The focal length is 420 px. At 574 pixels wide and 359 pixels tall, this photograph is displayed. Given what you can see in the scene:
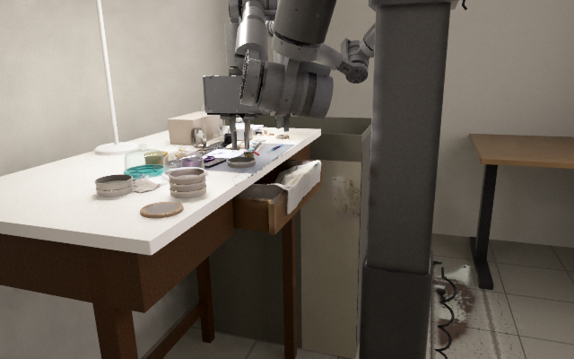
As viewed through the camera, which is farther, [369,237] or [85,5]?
[85,5]

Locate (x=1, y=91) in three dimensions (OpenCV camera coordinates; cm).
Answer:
(-76.5, -23.7, 113.0)

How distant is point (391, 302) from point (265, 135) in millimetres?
693

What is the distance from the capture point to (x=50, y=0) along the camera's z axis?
125.5 cm

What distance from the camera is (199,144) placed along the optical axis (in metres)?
1.275

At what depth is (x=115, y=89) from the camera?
5.051ft

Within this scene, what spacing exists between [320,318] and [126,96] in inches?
46.43

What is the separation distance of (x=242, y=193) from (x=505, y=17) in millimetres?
2320

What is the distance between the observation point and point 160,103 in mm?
1809

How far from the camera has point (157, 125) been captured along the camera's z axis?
5.891 feet

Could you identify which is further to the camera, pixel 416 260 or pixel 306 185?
pixel 306 185

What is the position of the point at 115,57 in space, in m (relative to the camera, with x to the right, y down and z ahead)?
(-0.622, -0.440, 1.529)

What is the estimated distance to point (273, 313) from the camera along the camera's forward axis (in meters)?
1.836

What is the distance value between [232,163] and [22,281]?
464mm

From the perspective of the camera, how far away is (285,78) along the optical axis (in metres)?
0.656

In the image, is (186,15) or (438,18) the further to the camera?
(186,15)

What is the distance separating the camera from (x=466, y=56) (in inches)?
104.44
